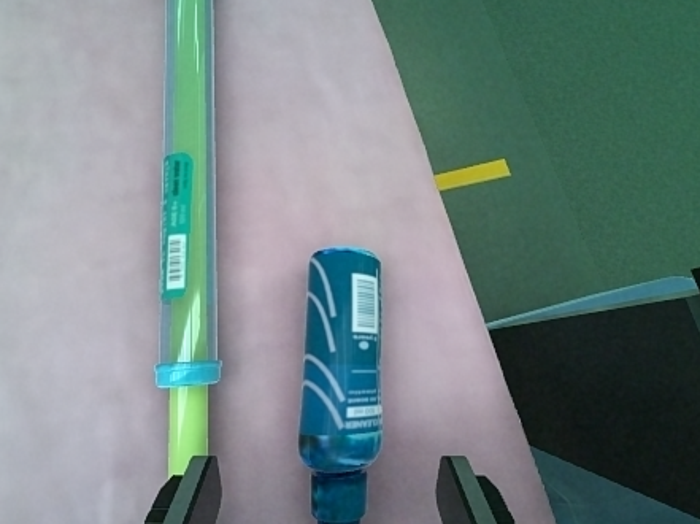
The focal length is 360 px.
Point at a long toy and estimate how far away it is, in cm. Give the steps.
Pixel: (189, 143)
Edge pixels: (162, 210), (215, 210)
Size in the image = 215 - 162 = 53 px
Actual size ≈ 2.7 cm
Depth = focal length · actual size / size in the image = 360 · 2.7 / 53 = 18.3 cm
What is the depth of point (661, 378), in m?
0.24
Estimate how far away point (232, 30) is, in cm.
24.6
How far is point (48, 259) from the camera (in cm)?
21.3
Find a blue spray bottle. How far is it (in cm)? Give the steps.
Pixel: (345, 324)
Edge pixels: (340, 248), (340, 522)
Size in the image = 522 - 248 = 274 px
Actual size ≈ 12.4 cm
Depth = focal length · actual size / size in the image = 360 · 12.4 / 274 = 16.3 cm
